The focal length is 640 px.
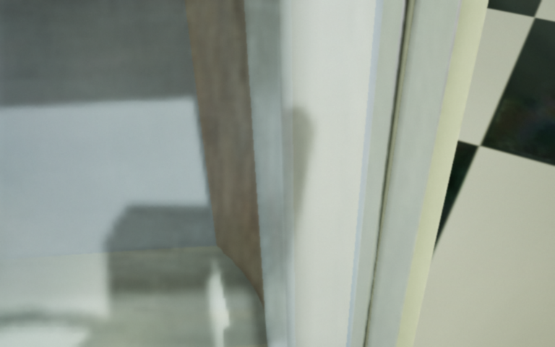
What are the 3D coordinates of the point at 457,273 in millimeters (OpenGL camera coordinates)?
(117, -65, -418)

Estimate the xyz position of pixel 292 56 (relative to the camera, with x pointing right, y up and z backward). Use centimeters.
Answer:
(0.2, 1.4, -7.4)

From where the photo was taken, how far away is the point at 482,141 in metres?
0.516

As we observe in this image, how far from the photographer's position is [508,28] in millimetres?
645

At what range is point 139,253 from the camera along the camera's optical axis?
24.6 centimetres

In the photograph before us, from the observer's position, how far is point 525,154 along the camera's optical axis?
50.2cm

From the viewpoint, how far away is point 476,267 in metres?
0.421

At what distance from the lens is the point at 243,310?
9.90 inches

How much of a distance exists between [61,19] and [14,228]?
0.090 m

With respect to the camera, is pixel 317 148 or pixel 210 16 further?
pixel 210 16

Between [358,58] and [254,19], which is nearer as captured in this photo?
[358,58]

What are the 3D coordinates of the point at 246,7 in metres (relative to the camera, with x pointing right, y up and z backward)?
(-0.007, 0.037, -0.145)

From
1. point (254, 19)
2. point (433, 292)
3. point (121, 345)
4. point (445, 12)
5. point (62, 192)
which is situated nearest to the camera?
point (254, 19)

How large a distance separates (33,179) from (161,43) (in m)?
0.071

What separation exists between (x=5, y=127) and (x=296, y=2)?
0.524 ft

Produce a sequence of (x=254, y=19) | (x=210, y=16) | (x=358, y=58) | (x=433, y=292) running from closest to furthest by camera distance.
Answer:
1. (x=358, y=58)
2. (x=254, y=19)
3. (x=210, y=16)
4. (x=433, y=292)

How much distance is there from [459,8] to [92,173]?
0.426 feet

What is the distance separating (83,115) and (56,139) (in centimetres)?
1.4

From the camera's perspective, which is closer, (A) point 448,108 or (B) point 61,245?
(A) point 448,108

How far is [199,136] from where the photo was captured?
8.23 inches

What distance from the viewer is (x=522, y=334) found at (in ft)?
1.255

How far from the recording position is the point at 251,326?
249 mm

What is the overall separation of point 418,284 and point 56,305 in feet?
0.464
